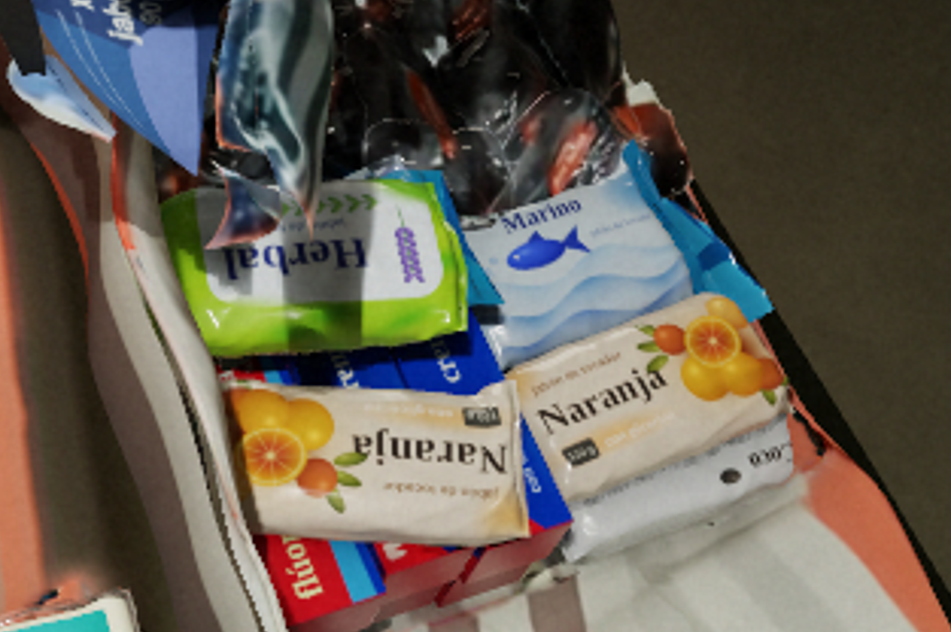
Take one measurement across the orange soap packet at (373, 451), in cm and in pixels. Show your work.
True size ≈ 5.2 cm
Endpoints: (373, 388), (373, 540)
Apparent size = 540 - 388 = 152 px
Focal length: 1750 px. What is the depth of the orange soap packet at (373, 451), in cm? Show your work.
Distance from the camera = focal length × true size / apparent size = 1750 × 5.2 / 152 = 59.9 cm
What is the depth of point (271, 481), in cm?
56.3
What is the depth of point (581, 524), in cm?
65.1
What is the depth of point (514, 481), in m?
0.579
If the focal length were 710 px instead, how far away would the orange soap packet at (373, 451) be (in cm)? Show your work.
Distance from the camera = focal length × true size / apparent size = 710 × 5.2 / 152 = 24.3 cm
